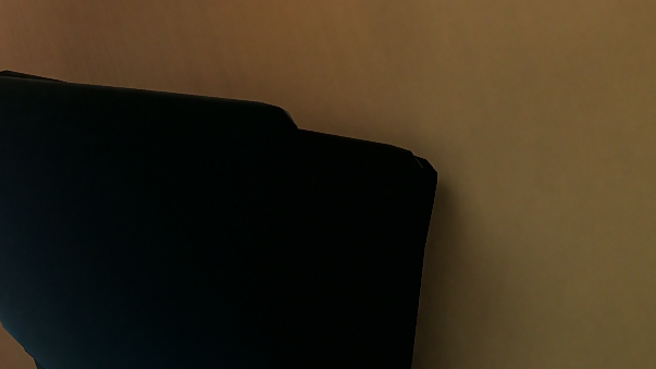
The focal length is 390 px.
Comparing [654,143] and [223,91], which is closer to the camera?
[654,143]

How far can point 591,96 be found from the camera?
84 mm

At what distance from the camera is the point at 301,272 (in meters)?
0.09

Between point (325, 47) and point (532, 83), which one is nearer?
point (532, 83)

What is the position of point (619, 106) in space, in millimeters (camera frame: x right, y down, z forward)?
(56, -16, 82)

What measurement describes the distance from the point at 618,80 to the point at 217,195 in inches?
3.18

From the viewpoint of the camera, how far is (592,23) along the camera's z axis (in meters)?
0.08

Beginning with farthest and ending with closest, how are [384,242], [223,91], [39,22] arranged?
[39,22] → [223,91] → [384,242]

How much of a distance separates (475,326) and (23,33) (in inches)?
9.57

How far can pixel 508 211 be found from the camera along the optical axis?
0.318ft

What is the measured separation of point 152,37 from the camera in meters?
0.14

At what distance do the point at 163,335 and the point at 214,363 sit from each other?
0.061 feet

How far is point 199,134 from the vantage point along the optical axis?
0.07 m

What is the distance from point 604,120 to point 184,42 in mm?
123

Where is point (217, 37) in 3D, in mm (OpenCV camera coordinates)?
(-38, -49, 125)

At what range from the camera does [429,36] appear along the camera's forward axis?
95 mm

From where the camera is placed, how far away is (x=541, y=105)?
3.47 inches
